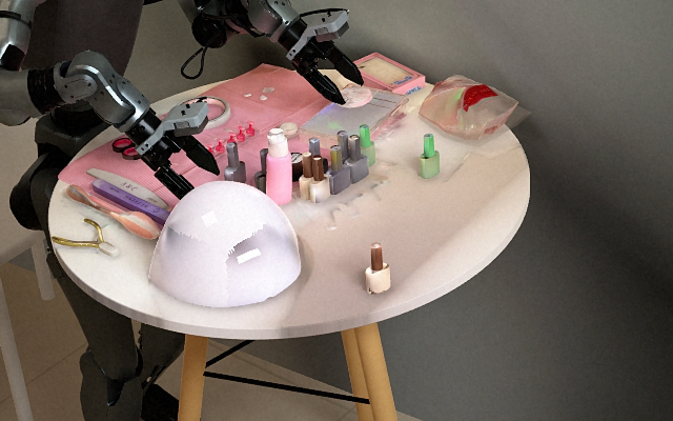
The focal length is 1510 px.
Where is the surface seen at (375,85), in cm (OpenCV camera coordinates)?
(6.4, -20.1, 244.4)

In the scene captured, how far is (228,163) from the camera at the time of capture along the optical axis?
7.272 ft

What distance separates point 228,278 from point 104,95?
324mm

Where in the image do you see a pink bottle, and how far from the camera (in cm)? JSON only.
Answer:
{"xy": [281, 172], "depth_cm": 215.0}

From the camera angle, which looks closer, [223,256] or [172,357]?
[223,256]

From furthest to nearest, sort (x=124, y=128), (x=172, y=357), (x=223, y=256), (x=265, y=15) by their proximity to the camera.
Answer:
(x=172, y=357) > (x=265, y=15) > (x=124, y=128) > (x=223, y=256)

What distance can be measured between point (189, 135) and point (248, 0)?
0.992ft

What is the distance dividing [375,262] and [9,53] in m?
0.620

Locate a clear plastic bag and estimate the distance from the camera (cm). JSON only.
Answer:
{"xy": [442, 111], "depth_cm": 233.1}

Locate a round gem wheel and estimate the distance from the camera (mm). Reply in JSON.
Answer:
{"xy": [348, 94], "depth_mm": 2352}

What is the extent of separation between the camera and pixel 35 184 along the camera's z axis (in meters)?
2.430

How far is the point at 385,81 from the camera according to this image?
2445 mm

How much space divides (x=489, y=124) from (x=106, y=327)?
0.709 meters

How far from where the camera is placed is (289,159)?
214.7cm

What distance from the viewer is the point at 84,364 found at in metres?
2.548

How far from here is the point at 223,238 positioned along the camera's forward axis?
1971mm

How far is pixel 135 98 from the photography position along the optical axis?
208.9cm

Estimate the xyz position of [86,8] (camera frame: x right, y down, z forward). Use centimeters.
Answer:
(-37.6, -30.3, 227.4)

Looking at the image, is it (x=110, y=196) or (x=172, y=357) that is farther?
(x=172, y=357)

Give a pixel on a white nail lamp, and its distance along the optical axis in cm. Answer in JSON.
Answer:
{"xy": [212, 268], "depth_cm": 196.8}

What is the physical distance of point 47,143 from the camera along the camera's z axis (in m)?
2.498

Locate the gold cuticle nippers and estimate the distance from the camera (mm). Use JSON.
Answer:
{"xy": [103, 248], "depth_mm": 2107}
